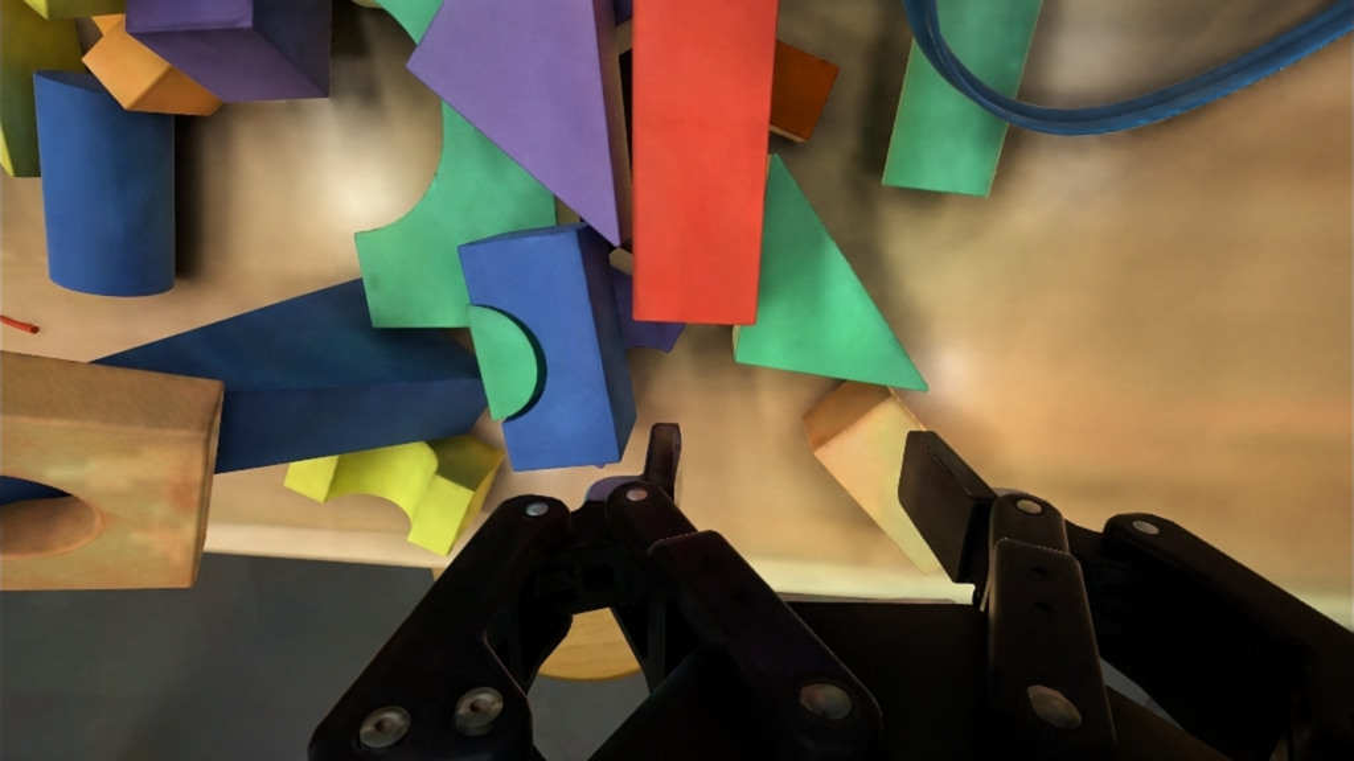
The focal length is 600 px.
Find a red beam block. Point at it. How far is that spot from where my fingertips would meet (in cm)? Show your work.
Where the fingertips would meet: pixel (787, 450), depth ≈ 16.7 cm
Red beam block: pixel (681, 115), depth ≈ 16.1 cm
Forward = object depth − fingertip depth = 16.1 − 16.7 = -0.6 cm
Right of the fingertips ≈ -3.0 cm
Down from the fingertips ≈ -9.1 cm
Straight-line distance = √(forward² + right² + down²) = √((-0.6)² + (-3.0)² + (-9.1)²) = 9.6 cm
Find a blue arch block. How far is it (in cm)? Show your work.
Location: (571, 418)
Opposite edges: (529, 228), (570, 467)
Apparent span = √((570 − 529)² + (467 − 228)²) = 242 px
True span ≈ 7.6 cm
Depth = focal length × true span ÷ apparent span = 600 × 7.6 ÷ 242 = 18.8 cm
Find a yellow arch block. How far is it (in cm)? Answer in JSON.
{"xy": [447, 478], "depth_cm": 24.7}
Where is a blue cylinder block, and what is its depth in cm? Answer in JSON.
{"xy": [134, 223], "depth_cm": 23.0}
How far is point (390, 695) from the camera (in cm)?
7.1
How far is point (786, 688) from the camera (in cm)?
6.8
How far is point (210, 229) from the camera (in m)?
0.257
